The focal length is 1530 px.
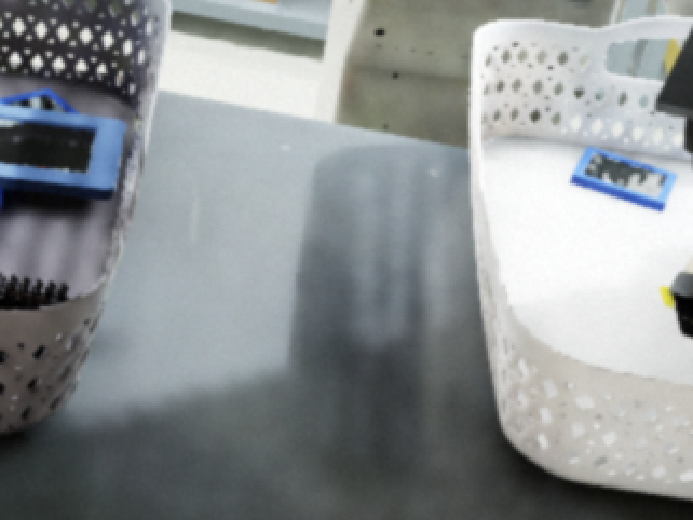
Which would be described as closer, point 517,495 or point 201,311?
point 517,495

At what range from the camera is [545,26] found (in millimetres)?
871

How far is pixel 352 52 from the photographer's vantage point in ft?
3.873

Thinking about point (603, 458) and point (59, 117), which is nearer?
point (603, 458)

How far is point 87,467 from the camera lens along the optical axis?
0.601 metres

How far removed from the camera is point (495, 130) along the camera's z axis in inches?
34.82

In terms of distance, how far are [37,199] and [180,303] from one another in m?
0.102

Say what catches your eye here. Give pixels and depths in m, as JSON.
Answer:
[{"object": "large blue mirror", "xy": [42, 158], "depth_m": 0.764}]

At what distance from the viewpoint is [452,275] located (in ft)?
2.501

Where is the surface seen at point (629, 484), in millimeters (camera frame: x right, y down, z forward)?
(118, 93, 635)

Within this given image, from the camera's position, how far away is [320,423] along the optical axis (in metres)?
0.646

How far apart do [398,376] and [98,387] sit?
13.3cm

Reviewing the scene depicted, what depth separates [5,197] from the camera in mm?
751

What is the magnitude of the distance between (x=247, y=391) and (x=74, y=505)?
4.09 inches

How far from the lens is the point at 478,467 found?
0.639 m

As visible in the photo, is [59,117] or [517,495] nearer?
[517,495]

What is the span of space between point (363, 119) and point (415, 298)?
50.1 centimetres

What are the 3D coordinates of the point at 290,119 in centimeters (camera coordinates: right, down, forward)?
(-3.2, -8.0, 87.4)
